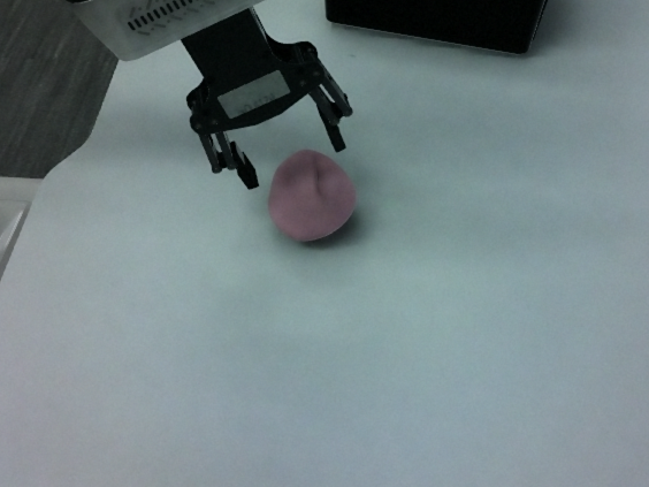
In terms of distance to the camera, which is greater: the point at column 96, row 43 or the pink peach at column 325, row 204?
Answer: point at column 96, row 43
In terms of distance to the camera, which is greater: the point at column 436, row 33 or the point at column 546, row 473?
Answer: point at column 436, row 33
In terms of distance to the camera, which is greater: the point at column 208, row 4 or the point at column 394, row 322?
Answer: point at column 394, row 322
